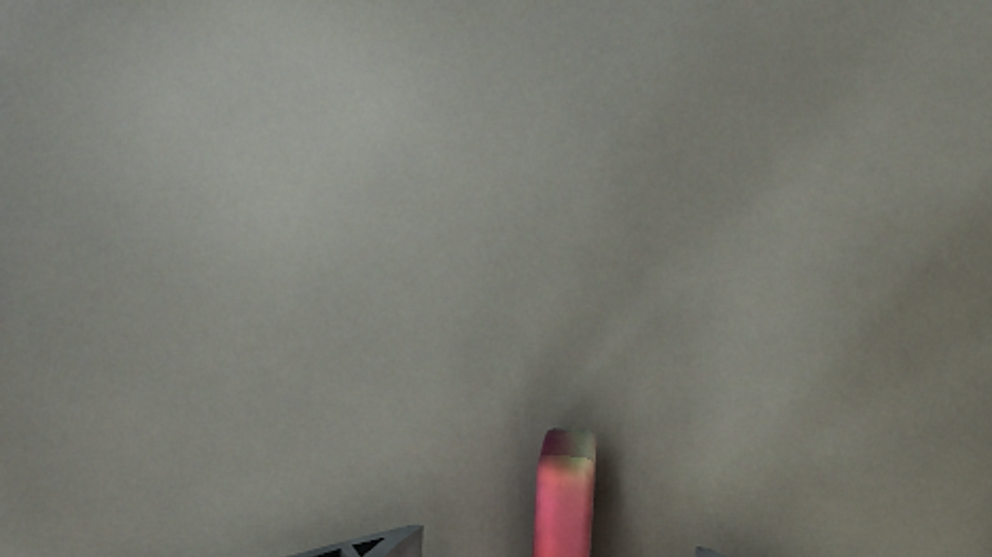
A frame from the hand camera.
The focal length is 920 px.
lateral offset of the surface at (759,231) from the gripper fingers?
[A] 2.6 cm to the right [B] 2.6 cm to the left
[A] 2.6 cm to the right
lateral offset of the surface at (372,308) from the gripper fingers?
[A] 2.6 cm to the right [B] 2.6 cm to the left
[B] 2.6 cm to the left
lateral offset of the surface at (605,481) from the gripper fingers?
0.6 cm to the right
